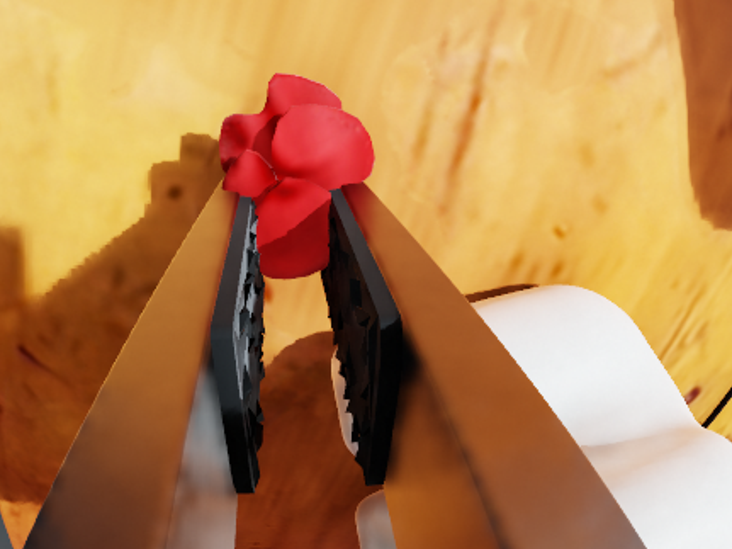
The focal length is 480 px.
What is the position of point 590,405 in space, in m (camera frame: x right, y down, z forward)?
(0.058, 0.032, 0.109)

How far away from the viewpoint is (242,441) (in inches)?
1.68

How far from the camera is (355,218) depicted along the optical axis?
0.064 meters

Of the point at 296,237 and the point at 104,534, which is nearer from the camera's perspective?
the point at 104,534

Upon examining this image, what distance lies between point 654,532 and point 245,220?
0.307 feet

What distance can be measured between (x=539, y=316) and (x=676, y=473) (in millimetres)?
53

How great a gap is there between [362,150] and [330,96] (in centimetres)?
1.1

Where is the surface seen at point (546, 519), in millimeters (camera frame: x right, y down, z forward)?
(10, 12, 21)

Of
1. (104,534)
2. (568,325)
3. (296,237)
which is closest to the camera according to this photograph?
(104,534)

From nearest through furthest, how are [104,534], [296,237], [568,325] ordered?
[104,534], [296,237], [568,325]

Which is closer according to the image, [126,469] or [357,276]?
[126,469]

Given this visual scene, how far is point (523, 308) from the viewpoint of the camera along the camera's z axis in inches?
4.81

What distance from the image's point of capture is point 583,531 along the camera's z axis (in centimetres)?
2.1

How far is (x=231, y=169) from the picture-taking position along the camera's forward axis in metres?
0.073

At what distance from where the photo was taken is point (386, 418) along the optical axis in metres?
0.044

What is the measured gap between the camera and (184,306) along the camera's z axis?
4.0 centimetres

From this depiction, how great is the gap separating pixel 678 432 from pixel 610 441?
2.0 centimetres

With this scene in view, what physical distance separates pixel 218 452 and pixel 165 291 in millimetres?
16

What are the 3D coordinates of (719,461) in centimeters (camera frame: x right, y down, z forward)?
(8.2, 4.0, 8.2)

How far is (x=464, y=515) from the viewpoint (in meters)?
0.026

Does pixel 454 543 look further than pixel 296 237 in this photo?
No

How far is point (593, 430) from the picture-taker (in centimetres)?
10.4
